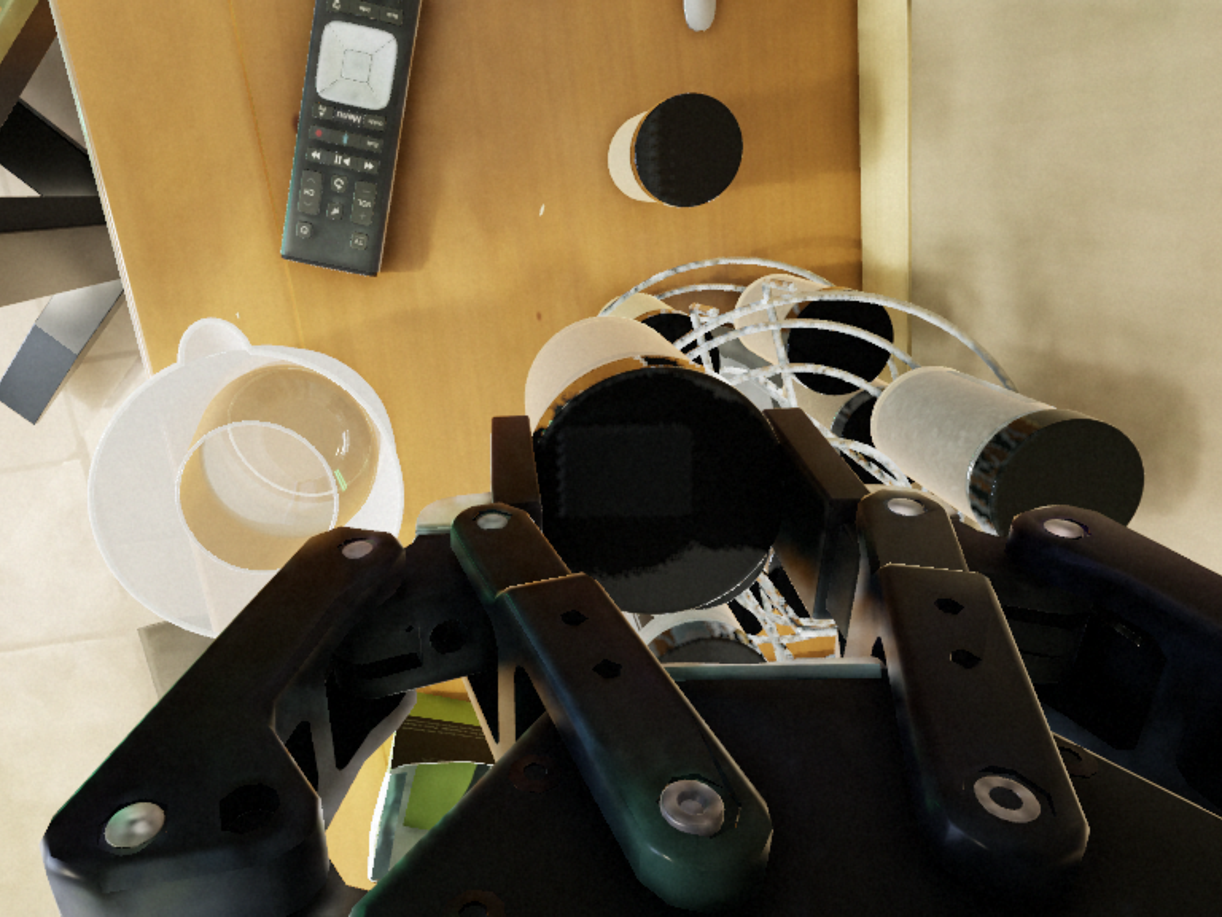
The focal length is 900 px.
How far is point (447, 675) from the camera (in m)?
0.13
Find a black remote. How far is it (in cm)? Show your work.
Position in the image: (357, 171)
Opposite edges: (299, 123), (399, 139)
Apparent span = √((399 − 299)² + (139 − 123)²) = 101 px
Real span ≈ 4.8 cm
Depth = focal length × real span / apparent span = 900 × 4.8 / 101 = 42.8 cm
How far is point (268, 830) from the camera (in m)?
0.08
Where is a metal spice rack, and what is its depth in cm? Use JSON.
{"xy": [747, 366], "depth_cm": 48.3}
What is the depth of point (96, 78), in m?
0.45
